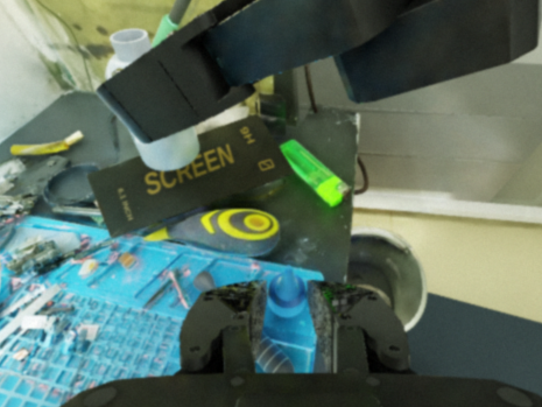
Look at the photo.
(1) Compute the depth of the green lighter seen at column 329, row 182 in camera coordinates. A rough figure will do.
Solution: Approx. 0.25 metres
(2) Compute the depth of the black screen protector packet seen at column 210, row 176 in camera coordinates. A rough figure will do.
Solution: Approx. 0.24 metres
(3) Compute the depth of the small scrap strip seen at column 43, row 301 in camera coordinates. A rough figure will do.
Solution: Approx. 0.20 metres
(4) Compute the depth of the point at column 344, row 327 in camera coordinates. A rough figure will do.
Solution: Approx. 0.10 metres
